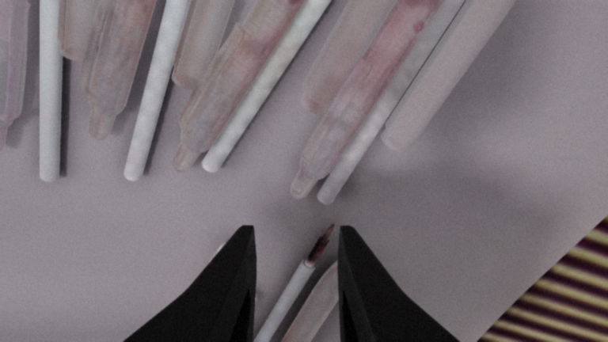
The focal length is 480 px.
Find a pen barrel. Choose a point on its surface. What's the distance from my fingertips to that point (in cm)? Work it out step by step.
Where the fingertips would meet: at (296, 244), depth ≈ 11.6 cm
Pen barrel: at (476, 34), depth ≈ 12.6 cm
Forward = object depth - fingertip depth = 12.6 - 11.6 = 1.0 cm
Right of the fingertips ≈ 4.7 cm
Down from the fingertips ≈ -5.4 cm
Distance = √(forward² + right² + down²) = √(1.0² + 4.7² + (-5.4)²) = 7.2 cm
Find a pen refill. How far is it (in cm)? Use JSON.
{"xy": [47, 70], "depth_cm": 13.7}
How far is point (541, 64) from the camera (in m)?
0.143
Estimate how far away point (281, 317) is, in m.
0.202
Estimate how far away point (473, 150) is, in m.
0.160
